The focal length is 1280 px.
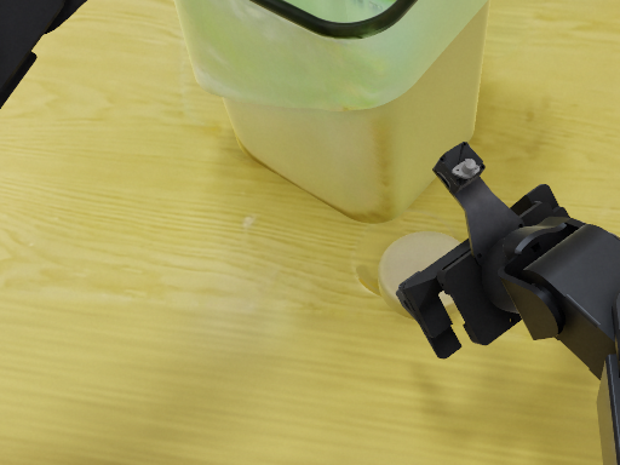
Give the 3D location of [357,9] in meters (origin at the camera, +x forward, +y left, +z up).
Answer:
(1.142, -0.043, 0.199)

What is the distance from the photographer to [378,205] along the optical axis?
1122 mm

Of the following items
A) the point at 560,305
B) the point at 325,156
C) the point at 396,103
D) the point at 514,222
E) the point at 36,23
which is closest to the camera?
the point at 36,23

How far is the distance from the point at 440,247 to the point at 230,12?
0.923 ft

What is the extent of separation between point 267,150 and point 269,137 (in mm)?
30

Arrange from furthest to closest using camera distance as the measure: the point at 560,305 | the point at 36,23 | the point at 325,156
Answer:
1. the point at 325,156
2. the point at 560,305
3. the point at 36,23

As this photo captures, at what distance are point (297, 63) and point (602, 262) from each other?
282mm

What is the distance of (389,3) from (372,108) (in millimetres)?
155

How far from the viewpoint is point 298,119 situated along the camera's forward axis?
1.07 m

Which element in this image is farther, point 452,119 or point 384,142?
point 452,119

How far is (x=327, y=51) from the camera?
3.048 ft

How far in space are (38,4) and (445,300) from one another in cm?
45.9

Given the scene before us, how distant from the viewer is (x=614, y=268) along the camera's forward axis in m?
0.84

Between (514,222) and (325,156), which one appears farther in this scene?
(325,156)

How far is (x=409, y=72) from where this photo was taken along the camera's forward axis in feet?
3.14

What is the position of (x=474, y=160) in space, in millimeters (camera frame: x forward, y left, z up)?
(910, -116, 51)

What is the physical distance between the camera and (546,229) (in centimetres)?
89.4

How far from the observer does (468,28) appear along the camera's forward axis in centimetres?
105.0

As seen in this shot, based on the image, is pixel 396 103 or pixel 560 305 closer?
pixel 560 305

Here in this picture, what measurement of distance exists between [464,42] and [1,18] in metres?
0.43

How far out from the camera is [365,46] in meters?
0.92

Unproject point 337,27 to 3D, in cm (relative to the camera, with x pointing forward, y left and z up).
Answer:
(90.8, -1.9, 14.5)

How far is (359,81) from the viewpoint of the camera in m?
0.94
